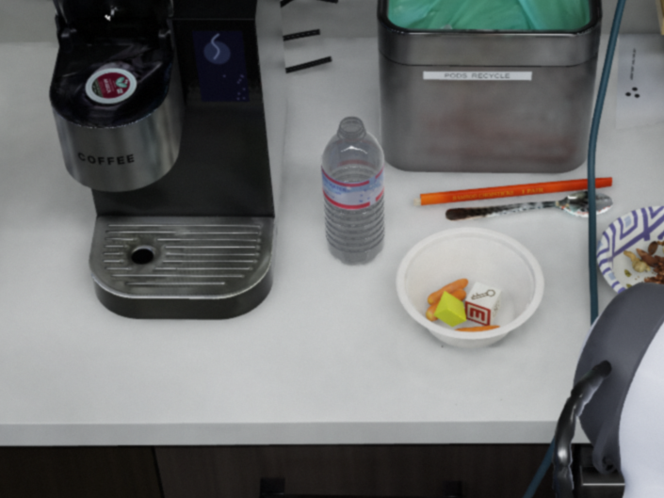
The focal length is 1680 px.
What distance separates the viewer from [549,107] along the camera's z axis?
1.878 m

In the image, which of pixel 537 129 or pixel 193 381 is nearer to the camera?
pixel 193 381

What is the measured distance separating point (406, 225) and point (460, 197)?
0.071 metres

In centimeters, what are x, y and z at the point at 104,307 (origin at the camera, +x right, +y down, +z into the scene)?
(-25.1, 6.4, 184.7)

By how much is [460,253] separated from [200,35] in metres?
0.384

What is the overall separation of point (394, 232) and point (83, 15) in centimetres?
45.0

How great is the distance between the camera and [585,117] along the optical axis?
190.3cm

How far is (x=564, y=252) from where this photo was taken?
73.80 inches

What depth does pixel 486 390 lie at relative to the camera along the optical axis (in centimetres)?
175.1

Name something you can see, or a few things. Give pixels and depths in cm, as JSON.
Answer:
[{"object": "teal power cable", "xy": [594, 314], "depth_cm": 177.6}, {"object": "drip tray", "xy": [121, 259], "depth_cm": 184.1}, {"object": "coffee maker", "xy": [148, 142], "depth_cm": 164.5}, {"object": "leaflet", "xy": [651, 70], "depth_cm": 206.8}, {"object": "clear plastic water bottle", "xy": [351, 159], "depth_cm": 175.3}]

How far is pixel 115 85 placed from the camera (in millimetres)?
1651

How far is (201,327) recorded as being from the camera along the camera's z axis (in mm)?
1823

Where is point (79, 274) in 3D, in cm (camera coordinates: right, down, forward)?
(-28.3, 2.9, 188.1)

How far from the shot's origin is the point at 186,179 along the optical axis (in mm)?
1836

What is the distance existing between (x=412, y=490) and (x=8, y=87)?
726 mm

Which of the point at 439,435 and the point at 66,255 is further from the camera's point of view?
the point at 66,255

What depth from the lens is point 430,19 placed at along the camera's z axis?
193.2 centimetres

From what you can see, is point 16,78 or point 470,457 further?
point 16,78
